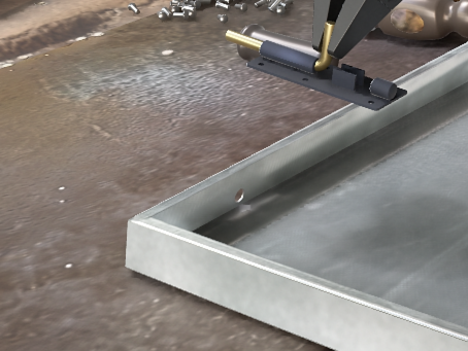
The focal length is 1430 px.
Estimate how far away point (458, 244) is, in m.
0.684
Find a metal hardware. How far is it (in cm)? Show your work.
Location: (334, 81)
Opposite edges: (308, 87), (331, 20)
Span in pixels = sqrt((331 - 308)^2 + (87 - 20)^2) = 71 px
Actual span ≈ 3.3 cm
Depth = focal length * actual span / span in pixels = 1430 * 3.3 / 71 = 66.5 cm
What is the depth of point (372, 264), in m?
0.671
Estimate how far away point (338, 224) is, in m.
0.711
